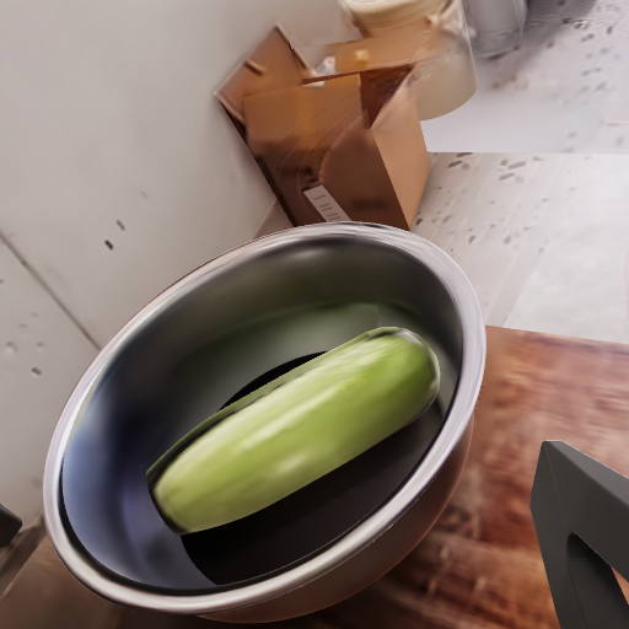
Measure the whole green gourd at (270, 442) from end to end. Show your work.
Physical size: about 18.3 cm
Edges: (155, 507), (434, 352)
Size in pixels = sqrt((434 - 155)^2 + (507 - 352)^2) = 319 px
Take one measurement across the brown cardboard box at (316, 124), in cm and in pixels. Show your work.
Physical size: about 48.7 cm
Edges: (229, 118), (422, 132)
Size in pixels = sqrt((422 - 229)^2 + (132 - 118)^2) = 194 px
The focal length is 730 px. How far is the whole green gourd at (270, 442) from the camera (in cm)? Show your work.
Depth = focal length * physical size / size in pixels = 730 * 18.3 / 319 = 41.9 cm
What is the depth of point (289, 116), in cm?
167.3
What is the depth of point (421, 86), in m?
1.643
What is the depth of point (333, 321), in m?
0.526
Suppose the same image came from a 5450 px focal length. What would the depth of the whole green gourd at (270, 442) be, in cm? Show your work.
Depth = focal length * physical size / size in pixels = 5450 * 18.3 / 319 = 312.6 cm
